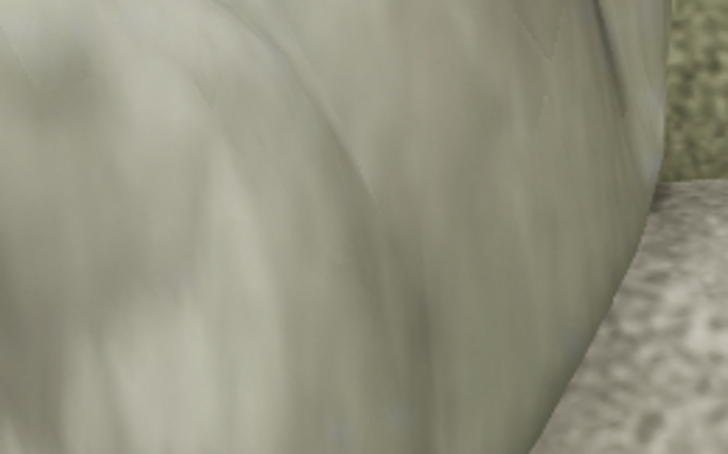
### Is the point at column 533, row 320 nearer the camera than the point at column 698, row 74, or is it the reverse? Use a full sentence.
Of the point at column 533, row 320 and the point at column 698, row 74, the camera is closer to the point at column 533, row 320.

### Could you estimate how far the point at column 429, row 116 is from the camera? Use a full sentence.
The estimated depth of the point at column 429, row 116 from the camera is 0.433 m.

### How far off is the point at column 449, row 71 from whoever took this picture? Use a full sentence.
The camera sees the point at column 449, row 71 at a depth of 0.433 m.

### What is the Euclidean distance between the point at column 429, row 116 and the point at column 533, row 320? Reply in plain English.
Straight-line distance, the point at column 429, row 116 to the point at column 533, row 320: 0.048 m.

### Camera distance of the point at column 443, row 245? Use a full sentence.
Looking through the camera, the point at column 443, row 245 is about 0.444 m away.

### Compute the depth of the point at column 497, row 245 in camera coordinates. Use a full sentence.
From the viewpoint of this photo, the point at column 497, row 245 is 0.454 m away.

